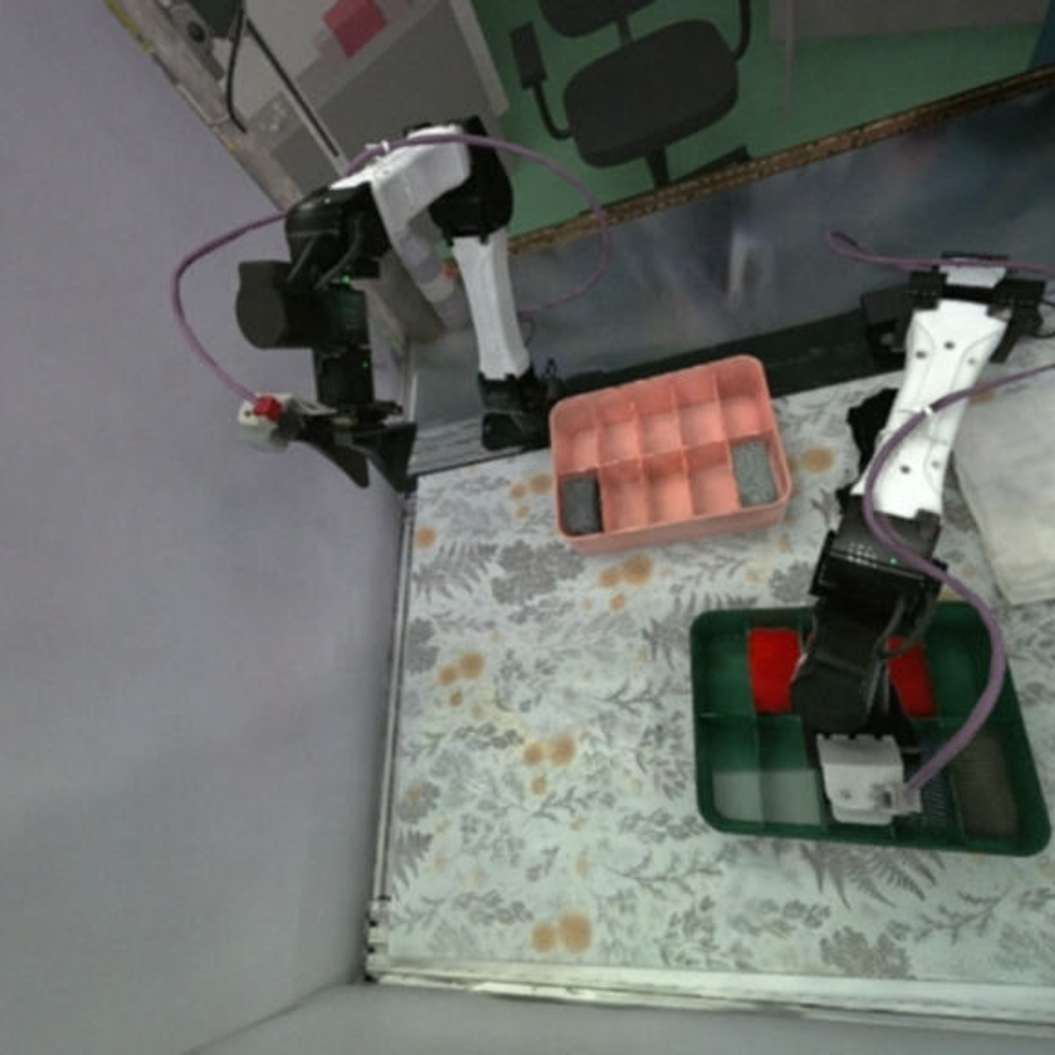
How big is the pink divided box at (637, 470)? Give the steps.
Real span ≈ 31.8 cm
Opposite edges: (553, 491), (780, 435)
Apparent span = √((780 - 553)² + (491 - 435)²) = 234 px
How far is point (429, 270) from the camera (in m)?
1.059
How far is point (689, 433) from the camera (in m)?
0.908
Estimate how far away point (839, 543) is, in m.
0.467
